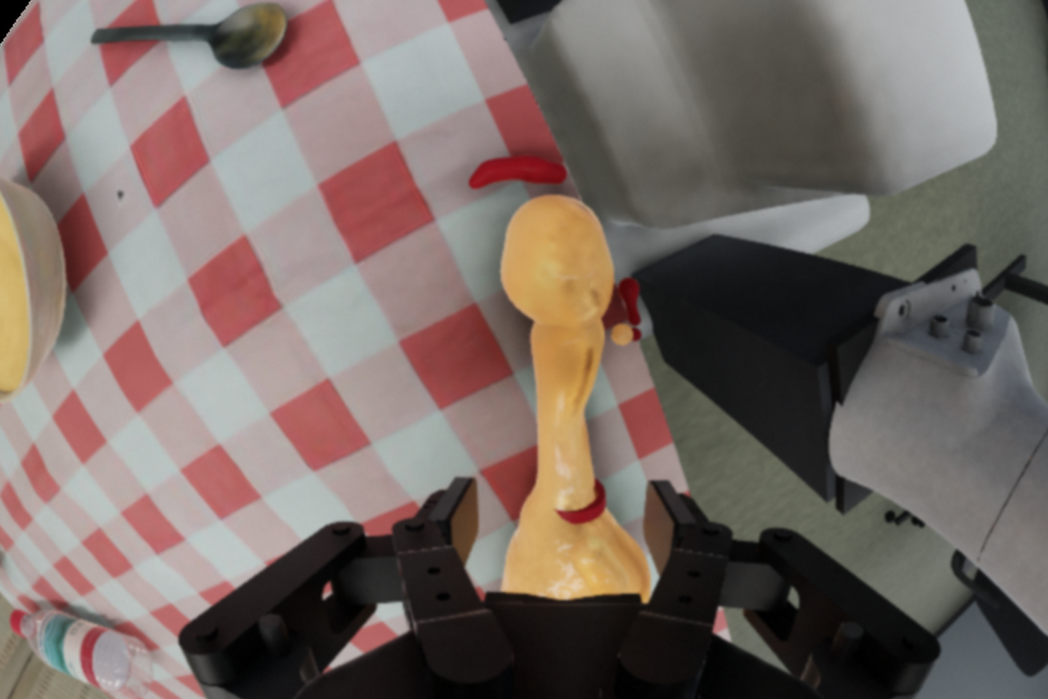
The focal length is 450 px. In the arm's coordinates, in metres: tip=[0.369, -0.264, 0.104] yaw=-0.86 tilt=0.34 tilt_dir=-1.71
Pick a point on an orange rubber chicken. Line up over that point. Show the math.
Orange rubber chicken: at (568, 296)
Spot straight below the gripper: (524, 405)
Error right in the picture ~ 0.011 m
Error up in the picture ~ 0.063 m
Picture right, in the arm's axes = (cos(yaw), sin(yaw)) = (cos(-0.86), sin(-0.86)) = (0.652, -0.758)
Picture up, in the arm's axes = (-sin(yaw), cos(yaw)) = (0.758, 0.652)
Move = error right * picture right + error up * picture up = 0.011 * (0.652, -0.758) + 0.063 * (0.758, 0.652) = (0.055, 0.033) m
Target = tip + move = (0.369, -0.264) + (0.055, 0.033) = (0.424, -0.231) m
Length of the move = sqrt(0.055**2 + 0.033**2) = 0.064 m
Lined up already (within 0.02 m)? 0.064 >= 0.02, so no
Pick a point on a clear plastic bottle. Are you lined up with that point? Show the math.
Clear plastic bottle: at (133, 677)
Spot straight below the gripper: (524, 405)
Error right in the picture ~ -0.361 m
Error up in the picture ~ -0.217 m
Picture right, in the arm's axes = (cos(yaw), sin(yaw)) = (cos(-0.86), sin(-0.86)) = (0.652, -0.758)
Picture up, in the arm's axes = (-sin(yaw), cos(yaw)) = (0.758, 0.652)
Move = error right * picture right + error up * picture up = -0.361 * (0.652, -0.758) + (-0.217) * (0.758, 0.652) = (-0.400, 0.132) m
Target = tip + move = (0.369, -0.264) + (-0.400, 0.132) = (-0.031, -0.132) m
Length of the move = sqrt((-0.400)**2 + 0.132**2) = 0.421 m
Lined up (within 0.02 m)? 0.421 >= 0.02, so no
